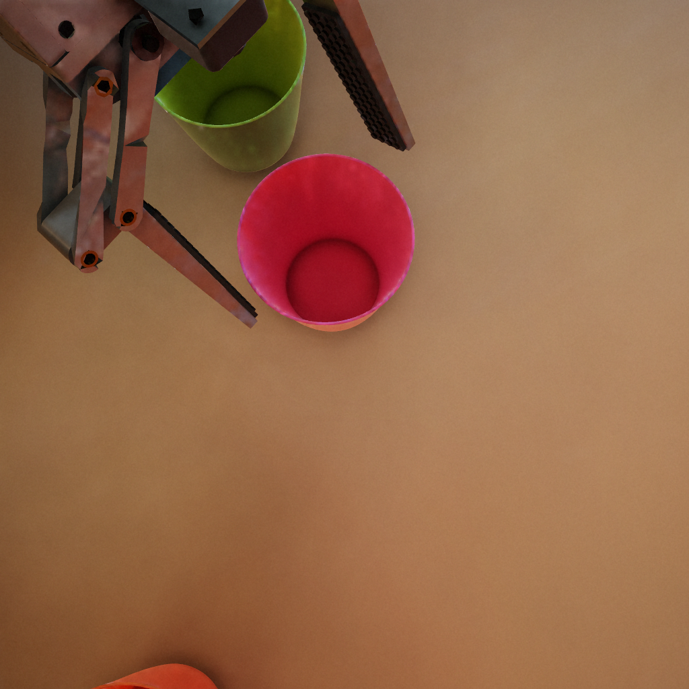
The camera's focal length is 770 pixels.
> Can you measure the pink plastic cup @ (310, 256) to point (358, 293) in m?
0.034 meters
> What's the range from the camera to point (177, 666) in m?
0.368 meters
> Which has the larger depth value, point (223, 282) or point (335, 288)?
Point (335, 288)
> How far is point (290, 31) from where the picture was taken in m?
0.367 meters
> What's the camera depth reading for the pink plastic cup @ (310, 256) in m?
0.417 meters
